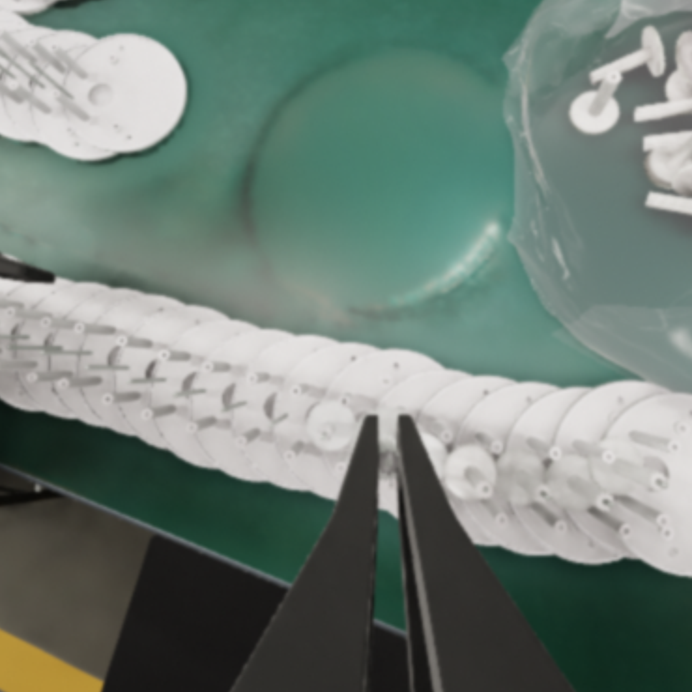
i need the depth for the spot at (255, 376)
Answer in m.
Maybe 0.181 metres.
the depth at the spot at (674, 135) (m)?
The camera is 0.172 metres from the spot at (674, 135).
Work out how far the spot at (305, 139) is from the camera's viewpoint. Answer in m.
It's 0.219 metres away.
